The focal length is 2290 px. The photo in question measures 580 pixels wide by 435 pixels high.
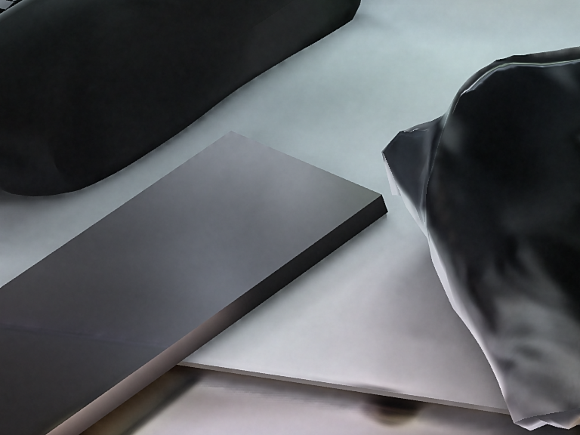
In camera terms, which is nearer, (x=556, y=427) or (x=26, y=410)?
(x=556, y=427)

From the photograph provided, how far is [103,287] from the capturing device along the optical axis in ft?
2.476

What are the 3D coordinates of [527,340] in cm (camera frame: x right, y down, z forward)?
(6.7, 3.5, 64.6)

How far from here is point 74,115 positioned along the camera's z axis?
2.622 feet

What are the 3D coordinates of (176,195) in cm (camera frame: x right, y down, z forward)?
(-3.9, -0.8, 78.3)

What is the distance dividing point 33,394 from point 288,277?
90mm

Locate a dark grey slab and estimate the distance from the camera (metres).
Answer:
(144,257), 0.761 metres

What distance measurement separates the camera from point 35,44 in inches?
31.91

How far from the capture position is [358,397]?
0.693 metres

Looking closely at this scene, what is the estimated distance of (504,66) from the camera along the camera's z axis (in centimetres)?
66.9

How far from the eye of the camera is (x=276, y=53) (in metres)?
0.840

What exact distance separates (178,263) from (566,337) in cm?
16.2

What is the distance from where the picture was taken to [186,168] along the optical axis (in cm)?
79.4

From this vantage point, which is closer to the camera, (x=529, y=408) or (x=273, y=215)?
(x=529, y=408)

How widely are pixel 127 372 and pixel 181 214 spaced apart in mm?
77

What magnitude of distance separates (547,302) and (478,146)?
0.051m

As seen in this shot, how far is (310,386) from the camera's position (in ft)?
2.311

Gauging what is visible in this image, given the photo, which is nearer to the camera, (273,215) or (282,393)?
(282,393)
